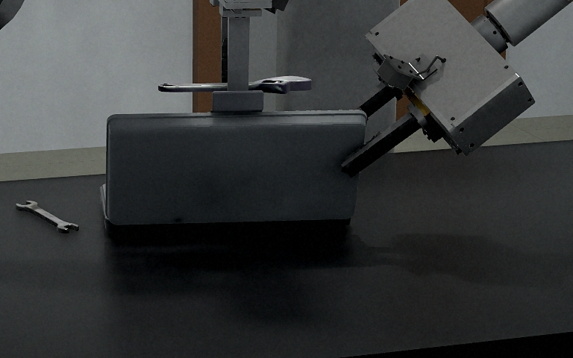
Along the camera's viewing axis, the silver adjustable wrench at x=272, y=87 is 173 cm out.
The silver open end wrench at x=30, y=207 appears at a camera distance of 179 cm.
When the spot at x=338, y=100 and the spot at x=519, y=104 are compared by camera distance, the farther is the spot at x=338, y=100.
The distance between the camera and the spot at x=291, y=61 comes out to 205 cm.
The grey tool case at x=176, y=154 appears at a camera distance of 164 cm.
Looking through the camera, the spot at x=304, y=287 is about 158 cm away.
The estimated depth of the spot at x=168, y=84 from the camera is 174 cm.
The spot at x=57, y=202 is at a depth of 183 cm.
